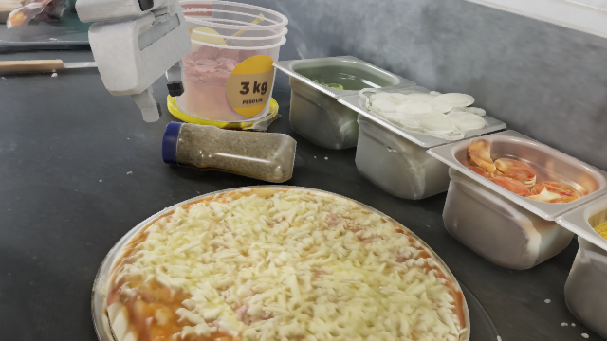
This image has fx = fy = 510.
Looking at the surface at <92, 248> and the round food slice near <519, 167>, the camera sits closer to the surface at <92, 248>.
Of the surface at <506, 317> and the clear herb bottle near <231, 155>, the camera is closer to the surface at <506, 317>.
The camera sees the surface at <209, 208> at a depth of 57.2 centimeters.
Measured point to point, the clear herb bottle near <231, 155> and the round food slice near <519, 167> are 36.4 centimeters apart.
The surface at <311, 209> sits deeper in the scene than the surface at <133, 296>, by 16.2 centimeters.
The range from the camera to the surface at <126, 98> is 87.9 centimeters.
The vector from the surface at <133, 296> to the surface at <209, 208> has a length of 15.5 centimeters.
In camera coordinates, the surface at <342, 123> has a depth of 76.8 centimeters.
